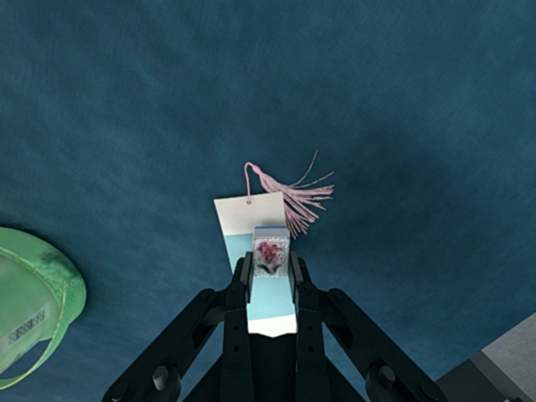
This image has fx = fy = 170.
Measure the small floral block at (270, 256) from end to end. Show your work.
Real span ≈ 4.8 cm
Edge pixels: (270, 226), (270, 277)
Span in pixels = 277 − 226 = 51 px
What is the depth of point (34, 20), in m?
0.127
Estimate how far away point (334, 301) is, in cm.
10.3
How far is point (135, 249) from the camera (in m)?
0.194
